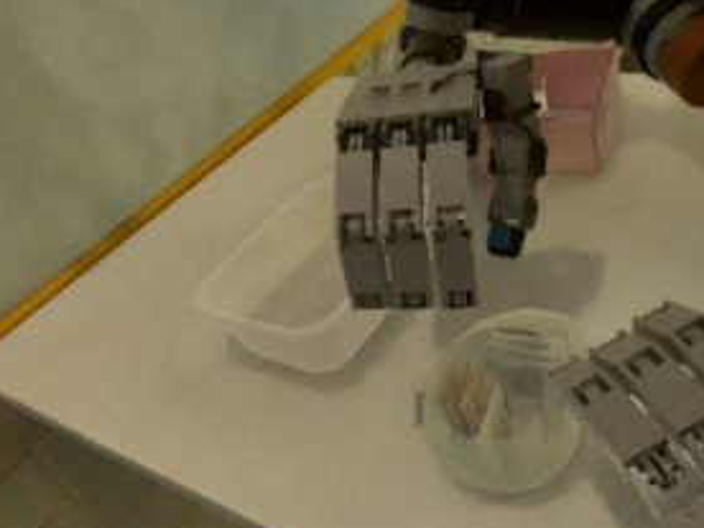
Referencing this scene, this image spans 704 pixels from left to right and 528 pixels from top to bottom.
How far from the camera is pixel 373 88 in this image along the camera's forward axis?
58.8 centimetres

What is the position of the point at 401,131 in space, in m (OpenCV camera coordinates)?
(0.038, -0.093, 0.505)

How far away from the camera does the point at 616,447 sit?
38.0cm

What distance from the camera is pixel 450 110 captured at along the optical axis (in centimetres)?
51.2

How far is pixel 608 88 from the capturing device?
0.866 metres

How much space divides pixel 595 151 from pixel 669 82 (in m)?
0.122

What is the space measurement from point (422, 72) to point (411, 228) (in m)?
0.173

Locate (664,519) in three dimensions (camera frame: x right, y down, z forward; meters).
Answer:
(0.148, 0.118, 0.347)

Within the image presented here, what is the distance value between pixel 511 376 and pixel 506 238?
0.111m

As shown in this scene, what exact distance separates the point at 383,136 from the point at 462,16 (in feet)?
0.891

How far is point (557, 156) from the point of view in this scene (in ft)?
2.791

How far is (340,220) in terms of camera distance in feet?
1.641

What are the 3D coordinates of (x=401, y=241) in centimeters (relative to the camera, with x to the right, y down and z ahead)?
(3.7, -1.7, 49.7)

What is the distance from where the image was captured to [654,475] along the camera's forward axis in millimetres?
362

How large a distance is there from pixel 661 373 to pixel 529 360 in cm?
18.1

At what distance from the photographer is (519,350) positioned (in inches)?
23.44

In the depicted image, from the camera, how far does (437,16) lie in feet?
2.307

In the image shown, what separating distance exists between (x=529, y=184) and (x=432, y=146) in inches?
5.18
